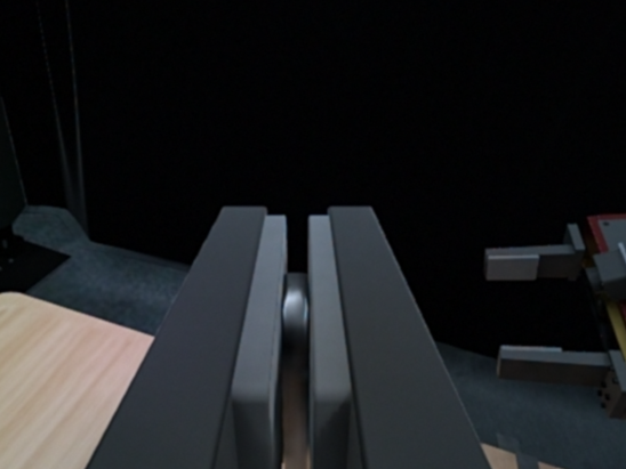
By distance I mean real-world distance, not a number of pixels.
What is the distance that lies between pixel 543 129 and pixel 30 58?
1230 mm

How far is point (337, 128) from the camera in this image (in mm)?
996

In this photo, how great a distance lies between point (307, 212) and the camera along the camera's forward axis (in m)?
1.131

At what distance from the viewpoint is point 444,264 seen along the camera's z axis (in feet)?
3.715

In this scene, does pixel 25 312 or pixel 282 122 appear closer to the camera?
pixel 25 312

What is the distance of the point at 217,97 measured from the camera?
41.09 inches

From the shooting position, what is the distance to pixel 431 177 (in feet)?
3.329

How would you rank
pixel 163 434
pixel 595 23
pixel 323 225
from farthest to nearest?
1. pixel 595 23
2. pixel 323 225
3. pixel 163 434

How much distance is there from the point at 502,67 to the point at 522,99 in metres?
0.079

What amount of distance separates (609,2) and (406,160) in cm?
45.5

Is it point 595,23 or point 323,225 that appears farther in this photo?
point 595,23

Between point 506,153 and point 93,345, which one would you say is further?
point 506,153

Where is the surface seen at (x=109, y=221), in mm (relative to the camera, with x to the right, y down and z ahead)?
(-577, -36, 1242)

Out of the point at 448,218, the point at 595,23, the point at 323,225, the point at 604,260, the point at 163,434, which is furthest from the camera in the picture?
the point at 448,218

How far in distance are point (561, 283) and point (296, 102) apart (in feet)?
2.551

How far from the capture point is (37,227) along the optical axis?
5.115 ft

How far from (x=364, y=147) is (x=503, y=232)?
38.2 centimetres

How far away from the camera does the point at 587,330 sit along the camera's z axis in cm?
115.7

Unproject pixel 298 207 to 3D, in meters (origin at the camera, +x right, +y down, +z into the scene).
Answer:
(-0.037, -0.071, 1.133)

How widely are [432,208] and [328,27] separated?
462 millimetres

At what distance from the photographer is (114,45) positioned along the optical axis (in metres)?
0.991

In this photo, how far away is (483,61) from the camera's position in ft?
2.828

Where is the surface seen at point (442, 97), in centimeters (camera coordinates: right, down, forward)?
(27.5, -29.1, 94.4)
